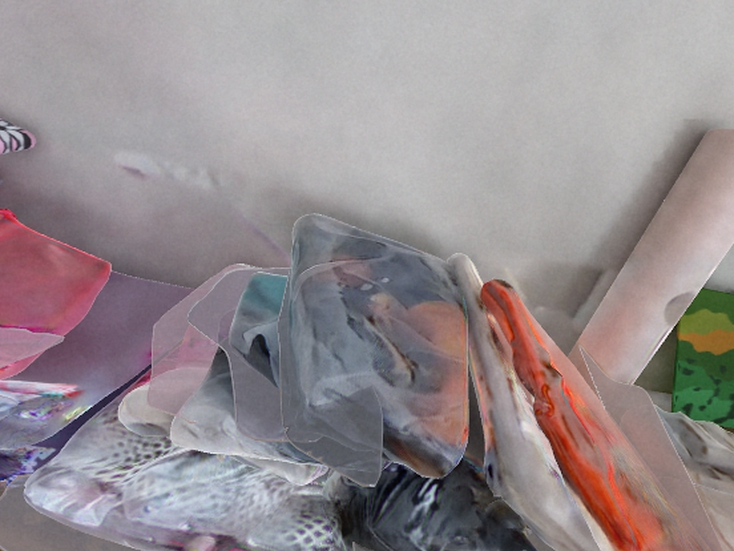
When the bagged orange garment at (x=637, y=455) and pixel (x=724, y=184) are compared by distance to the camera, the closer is the bagged orange garment at (x=637, y=455).
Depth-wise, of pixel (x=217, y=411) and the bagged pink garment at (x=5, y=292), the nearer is pixel (x=217, y=411).
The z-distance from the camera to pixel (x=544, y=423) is 19.6 cm.
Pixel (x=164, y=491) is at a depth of 19.2 cm.
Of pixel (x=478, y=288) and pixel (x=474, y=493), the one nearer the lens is pixel (x=474, y=493).
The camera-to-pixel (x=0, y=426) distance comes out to 18.3 cm.
